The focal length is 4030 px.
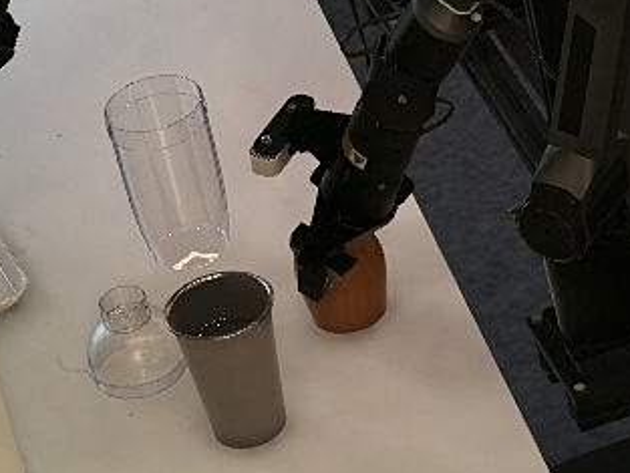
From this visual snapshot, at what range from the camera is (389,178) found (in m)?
3.228

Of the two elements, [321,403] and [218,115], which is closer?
[321,403]

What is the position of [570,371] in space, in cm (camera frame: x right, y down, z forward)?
(20.4, 10.8, 322.0)

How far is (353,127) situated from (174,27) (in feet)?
2.034

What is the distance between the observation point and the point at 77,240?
354.1 cm

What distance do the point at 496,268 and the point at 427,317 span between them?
1290 mm

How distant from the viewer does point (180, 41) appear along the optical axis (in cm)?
377.4

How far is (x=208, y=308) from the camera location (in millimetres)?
3250

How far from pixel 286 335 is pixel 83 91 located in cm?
46.9

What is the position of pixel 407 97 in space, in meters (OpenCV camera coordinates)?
(0.072, -0.108, 3.146)

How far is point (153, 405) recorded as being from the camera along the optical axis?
10.908 feet

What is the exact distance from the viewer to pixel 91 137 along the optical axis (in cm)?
367.0

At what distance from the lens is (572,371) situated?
10.564 feet

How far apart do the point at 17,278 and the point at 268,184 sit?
0.790 feet

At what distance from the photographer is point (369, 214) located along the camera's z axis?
326.0cm

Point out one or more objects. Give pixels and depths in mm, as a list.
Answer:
- clear cup (141,133): 3373 mm
- clear dome (115,355): 3319 mm
- grey metal cup (222,337): 3168 mm
